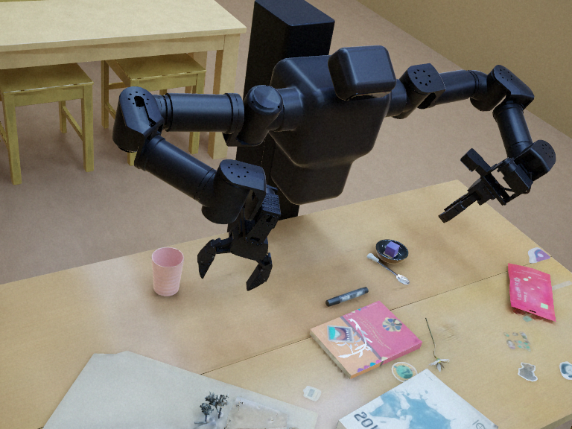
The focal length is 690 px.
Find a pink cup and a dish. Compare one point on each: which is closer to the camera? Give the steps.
Pink cup: at (162, 280), depth ~ 167.4 cm
Dish: at (381, 247), depth ~ 197.9 cm
Comparison: 167.4 < 197.9
Closer: pink cup
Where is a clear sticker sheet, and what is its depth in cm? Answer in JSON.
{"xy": [515, 342], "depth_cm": 175.9}
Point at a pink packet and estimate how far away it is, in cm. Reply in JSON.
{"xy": [530, 291], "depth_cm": 191.6}
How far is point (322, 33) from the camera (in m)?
1.76
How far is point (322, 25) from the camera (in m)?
1.75
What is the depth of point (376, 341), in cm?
166.8
